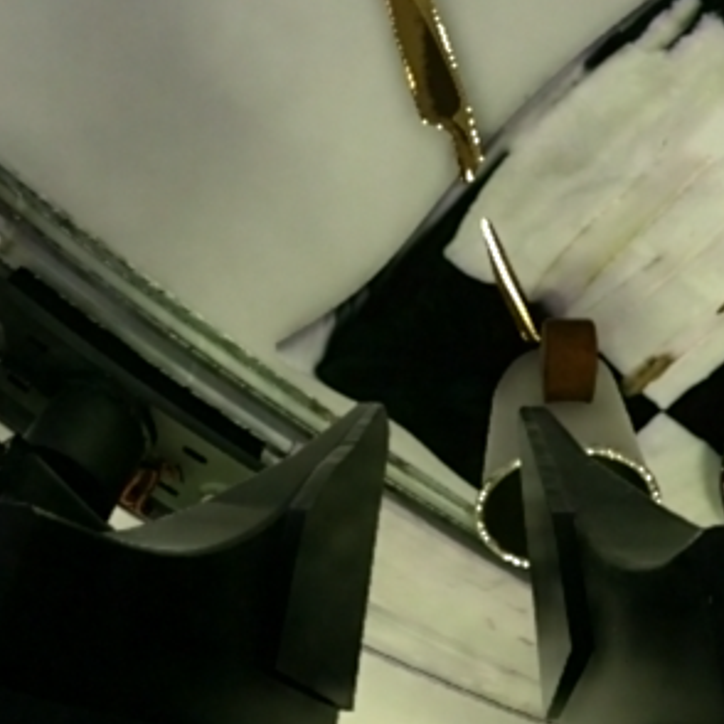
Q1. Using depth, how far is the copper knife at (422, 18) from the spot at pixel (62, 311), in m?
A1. 0.251 m

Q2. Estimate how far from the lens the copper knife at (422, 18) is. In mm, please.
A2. 244 mm

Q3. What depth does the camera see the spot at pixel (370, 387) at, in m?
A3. 0.344 m

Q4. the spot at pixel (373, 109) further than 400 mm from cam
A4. No

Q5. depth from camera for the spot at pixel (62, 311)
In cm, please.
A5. 36.3 cm

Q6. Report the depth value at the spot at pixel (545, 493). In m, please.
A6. 0.092 m

